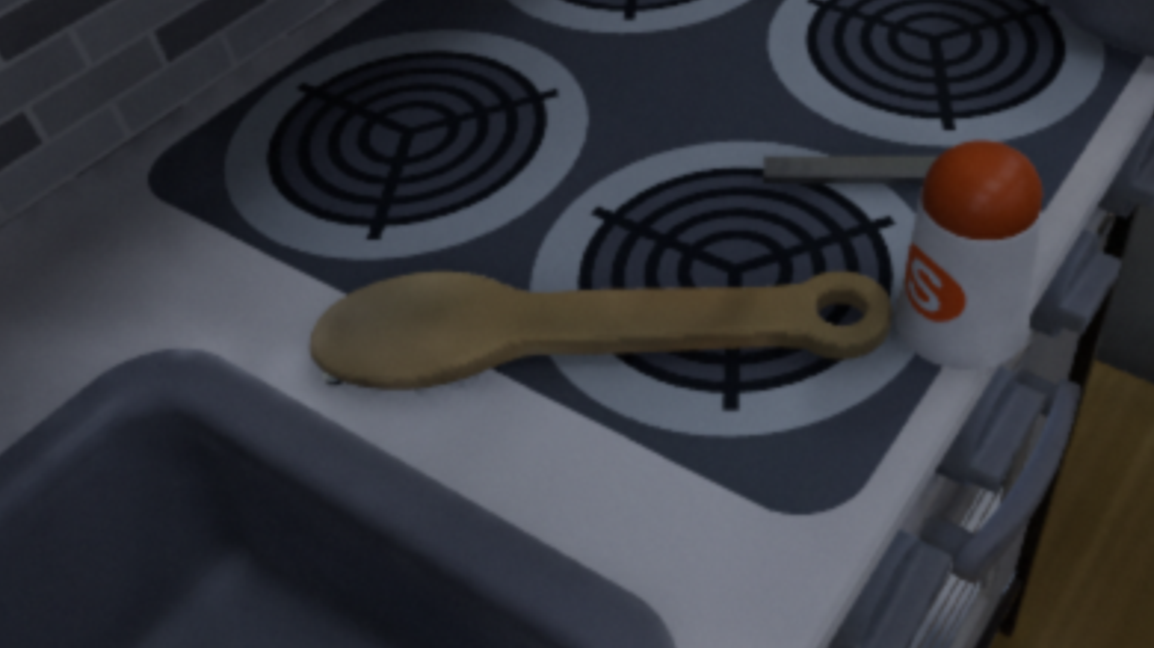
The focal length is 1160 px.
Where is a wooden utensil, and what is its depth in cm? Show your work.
Pixel: (392, 324)
Edge pixels: (313, 331), (890, 331)
Apparent size = 890 - 313 = 577 px
Actual size: about 15.7 cm
Depth = focal length * actual size / apparent size = 1160 * 15.7 / 577 = 31.6 cm
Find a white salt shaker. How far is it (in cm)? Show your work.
Pixel: (986, 252)
Edge pixels: (911, 243), (1035, 267)
Apparent size = sqrt((1035 - 911)^2 + (267 - 243)^2) = 126 px
Actual size: about 3.1 cm
Depth = focal length * actual size / apparent size = 1160 * 3.1 / 126 = 28.5 cm
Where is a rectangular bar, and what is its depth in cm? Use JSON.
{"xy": [797, 173], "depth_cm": 35.8}
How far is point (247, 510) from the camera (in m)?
0.326
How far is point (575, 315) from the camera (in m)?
0.314
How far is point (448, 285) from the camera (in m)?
0.324
